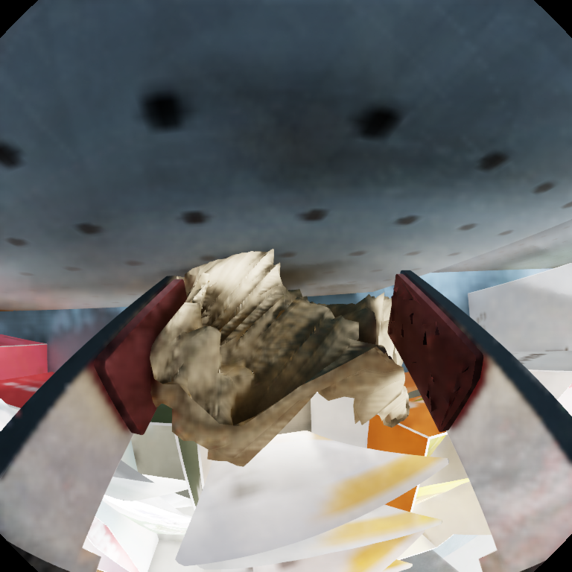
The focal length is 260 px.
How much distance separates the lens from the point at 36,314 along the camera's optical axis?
15.2 centimetres

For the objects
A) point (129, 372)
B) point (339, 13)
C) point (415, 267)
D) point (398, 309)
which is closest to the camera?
point (339, 13)

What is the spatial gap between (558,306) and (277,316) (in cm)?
22.1

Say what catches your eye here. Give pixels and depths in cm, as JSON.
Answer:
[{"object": "beige crumpled cloth", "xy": [211, 376], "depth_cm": 5.4}]

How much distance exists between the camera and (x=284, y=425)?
0.054m

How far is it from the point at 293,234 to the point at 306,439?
0.114 metres

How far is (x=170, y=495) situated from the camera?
90 millimetres

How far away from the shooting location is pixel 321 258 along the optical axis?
0.090 meters

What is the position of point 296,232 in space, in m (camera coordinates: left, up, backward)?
(-0.002, 0.013, -0.063)

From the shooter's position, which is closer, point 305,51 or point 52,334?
point 305,51

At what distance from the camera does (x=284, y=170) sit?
3.7cm

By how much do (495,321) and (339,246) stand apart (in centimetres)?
22.3

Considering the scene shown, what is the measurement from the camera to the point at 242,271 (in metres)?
0.075

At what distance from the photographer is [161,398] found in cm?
5.1

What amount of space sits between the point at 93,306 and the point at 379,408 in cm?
19.3

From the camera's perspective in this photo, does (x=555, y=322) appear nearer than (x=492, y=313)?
Yes

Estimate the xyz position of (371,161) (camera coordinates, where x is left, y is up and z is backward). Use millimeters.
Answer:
(-13, 19, -35)

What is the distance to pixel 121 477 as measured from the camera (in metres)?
0.060
